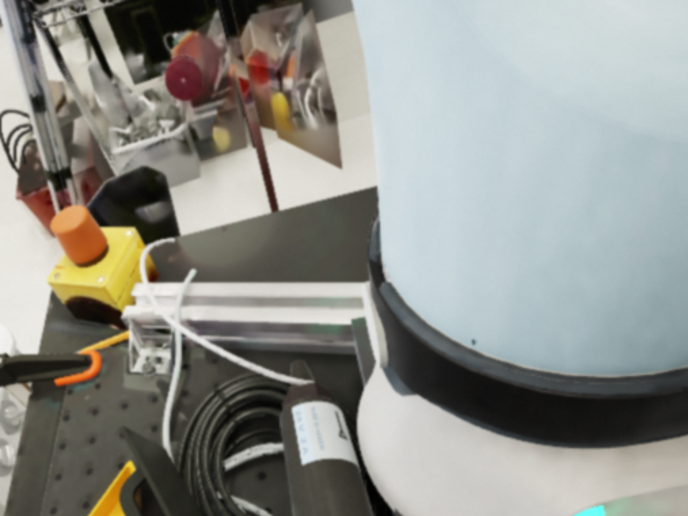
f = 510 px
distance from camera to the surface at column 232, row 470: 334 millimeters
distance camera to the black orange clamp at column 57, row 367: 384 millimeters
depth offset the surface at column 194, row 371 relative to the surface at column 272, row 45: -1468 millimeters
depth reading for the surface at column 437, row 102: 117 millimeters
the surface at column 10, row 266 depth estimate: 1582 millimeters
